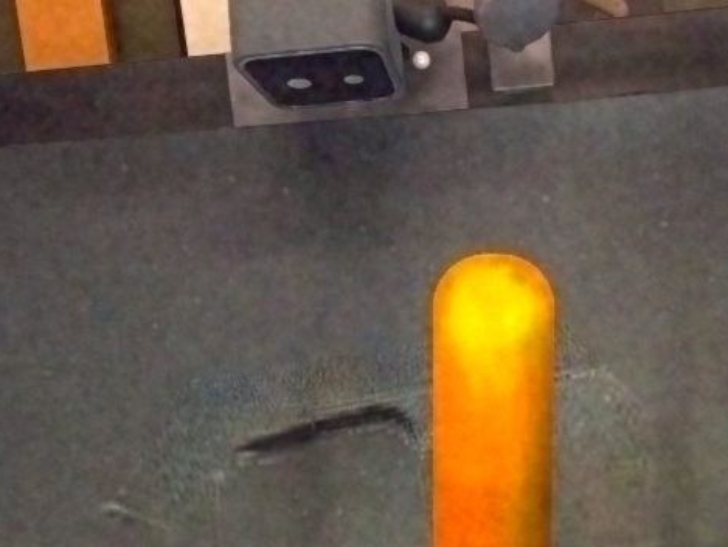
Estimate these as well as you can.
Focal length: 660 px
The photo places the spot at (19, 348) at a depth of 271 mm.
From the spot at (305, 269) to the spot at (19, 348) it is 108 mm.
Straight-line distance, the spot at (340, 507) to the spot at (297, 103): 147 mm.
